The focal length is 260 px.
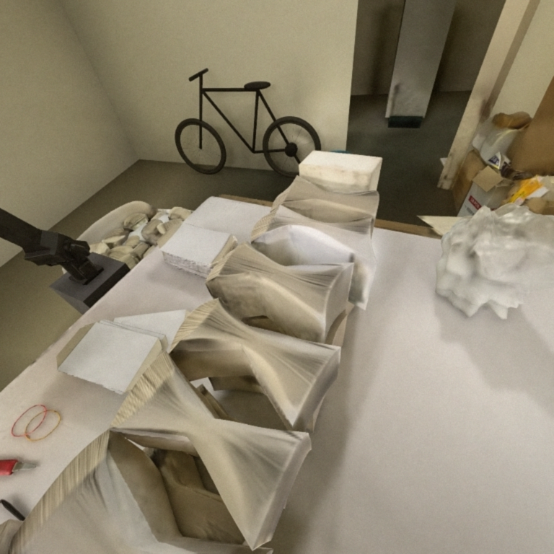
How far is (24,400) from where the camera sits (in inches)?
19.33

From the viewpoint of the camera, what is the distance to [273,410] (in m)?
0.433

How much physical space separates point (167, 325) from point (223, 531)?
0.342m

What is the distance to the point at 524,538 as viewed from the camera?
311 millimetres

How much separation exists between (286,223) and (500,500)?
0.460 m

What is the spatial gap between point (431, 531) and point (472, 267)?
39.5 centimetres

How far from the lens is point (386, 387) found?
438mm

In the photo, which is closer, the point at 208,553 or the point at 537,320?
the point at 208,553

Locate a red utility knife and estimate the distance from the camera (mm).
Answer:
[17,466], 414 mm

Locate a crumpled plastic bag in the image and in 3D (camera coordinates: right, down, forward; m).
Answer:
(475, 265), at (0.350, -0.021, 0.468)

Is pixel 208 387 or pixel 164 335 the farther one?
pixel 164 335

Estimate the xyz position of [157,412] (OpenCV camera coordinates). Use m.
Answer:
(-0.112, 0.127, 0.247)

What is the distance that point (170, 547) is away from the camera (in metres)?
0.209

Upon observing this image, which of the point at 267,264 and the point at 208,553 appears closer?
the point at 208,553

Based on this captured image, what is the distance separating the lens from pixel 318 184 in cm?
50.2

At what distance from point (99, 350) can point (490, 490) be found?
639mm

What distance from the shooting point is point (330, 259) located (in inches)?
15.34

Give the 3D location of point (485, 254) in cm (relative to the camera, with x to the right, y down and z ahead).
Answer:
(34.7, -3.7, 43.9)

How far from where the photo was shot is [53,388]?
0.501 meters
